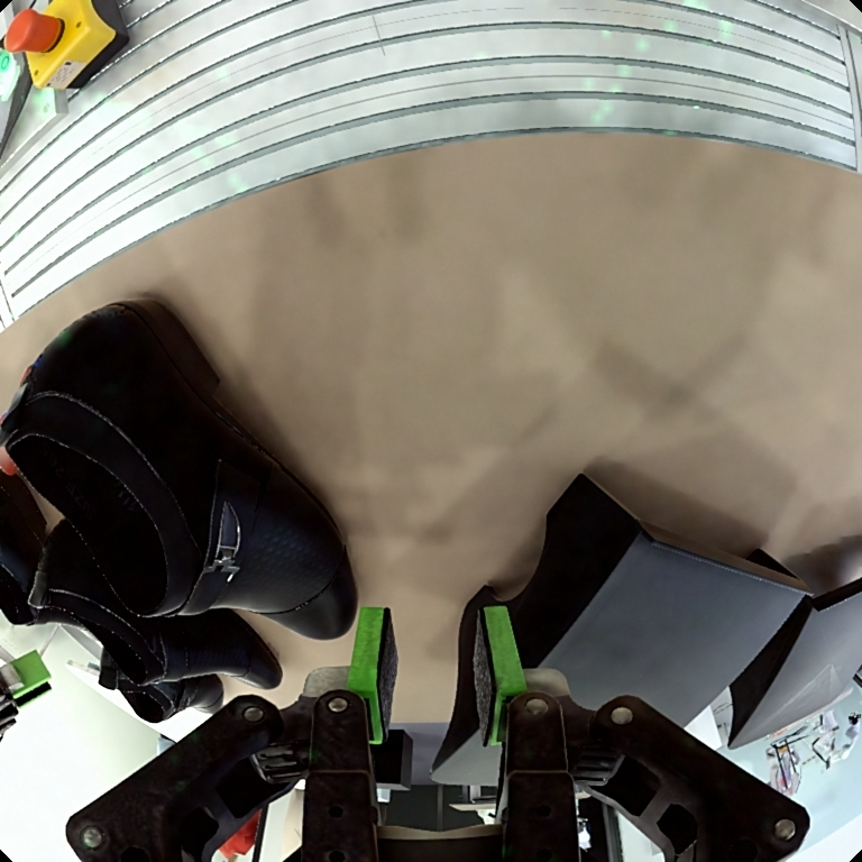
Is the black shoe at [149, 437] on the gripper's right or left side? Looks like left.
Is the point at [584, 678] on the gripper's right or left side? Looks like right.
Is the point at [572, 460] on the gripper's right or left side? Looks like right.
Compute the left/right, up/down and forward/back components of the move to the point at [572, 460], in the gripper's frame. Measured from the fingertips in the end effector's frame, the point at [572, 460] lies 77 mm right, 28 mm up and 106 mm forward.
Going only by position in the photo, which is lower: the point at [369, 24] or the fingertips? In the photo, the fingertips appear lower than the point at [369, 24].
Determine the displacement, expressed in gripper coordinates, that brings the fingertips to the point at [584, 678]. Move the gripper 86 mm right, 89 mm down and 58 mm forward.
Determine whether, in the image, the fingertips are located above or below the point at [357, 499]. The fingertips appear below the point at [357, 499] in the image.
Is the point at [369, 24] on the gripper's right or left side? Looks like left.
